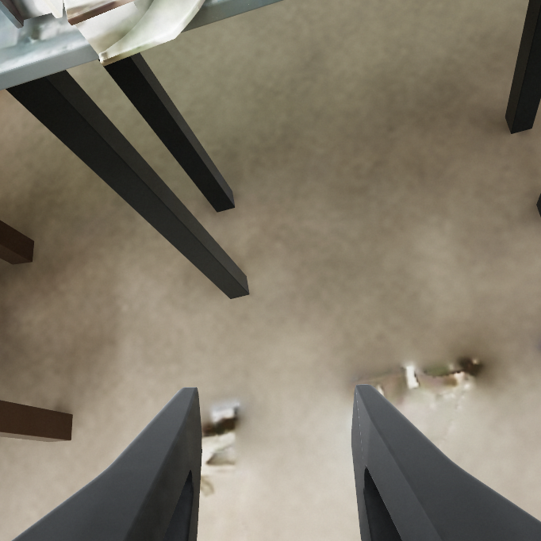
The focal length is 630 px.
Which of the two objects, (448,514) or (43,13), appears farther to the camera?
(43,13)

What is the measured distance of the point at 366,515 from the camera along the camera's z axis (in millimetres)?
102

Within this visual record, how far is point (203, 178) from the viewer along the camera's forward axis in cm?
115.0

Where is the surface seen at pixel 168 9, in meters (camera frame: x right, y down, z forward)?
(-0.043, -0.109, 0.264)

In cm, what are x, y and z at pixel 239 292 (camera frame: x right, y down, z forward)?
(-5.8, 4.1, 118.8)

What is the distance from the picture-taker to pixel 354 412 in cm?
11.3

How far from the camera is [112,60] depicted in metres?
0.266

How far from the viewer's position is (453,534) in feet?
0.208

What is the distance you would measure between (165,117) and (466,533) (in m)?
0.951

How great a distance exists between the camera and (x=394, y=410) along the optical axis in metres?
0.098

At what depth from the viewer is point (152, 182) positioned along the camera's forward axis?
79.5 cm

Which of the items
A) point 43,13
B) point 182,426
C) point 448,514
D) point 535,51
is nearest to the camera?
point 448,514

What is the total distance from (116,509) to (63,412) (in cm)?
120.2

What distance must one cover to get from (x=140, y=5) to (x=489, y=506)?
249 mm

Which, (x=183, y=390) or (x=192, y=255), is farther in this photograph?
(x=192, y=255)

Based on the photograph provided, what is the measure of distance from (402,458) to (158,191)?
0.755 meters

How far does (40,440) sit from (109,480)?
121.1 cm

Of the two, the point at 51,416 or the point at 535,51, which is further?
the point at 51,416

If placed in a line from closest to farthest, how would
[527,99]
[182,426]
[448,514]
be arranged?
[448,514] → [182,426] → [527,99]

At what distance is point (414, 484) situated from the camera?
0.074 metres

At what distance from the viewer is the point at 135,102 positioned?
0.917 meters

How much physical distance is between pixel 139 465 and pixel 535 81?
1.113 m

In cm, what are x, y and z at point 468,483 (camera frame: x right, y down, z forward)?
(2.3, 2.5, 7.4)
